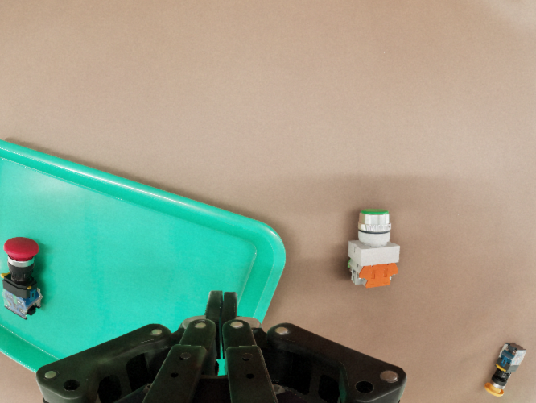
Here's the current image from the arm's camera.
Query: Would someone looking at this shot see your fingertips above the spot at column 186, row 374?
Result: yes
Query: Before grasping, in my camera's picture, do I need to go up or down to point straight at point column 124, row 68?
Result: up
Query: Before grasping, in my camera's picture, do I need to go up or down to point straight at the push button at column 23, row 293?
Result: down
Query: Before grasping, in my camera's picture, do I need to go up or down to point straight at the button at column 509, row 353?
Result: down
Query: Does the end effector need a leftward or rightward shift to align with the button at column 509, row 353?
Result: right
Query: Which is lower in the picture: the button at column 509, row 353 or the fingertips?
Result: the button at column 509, row 353
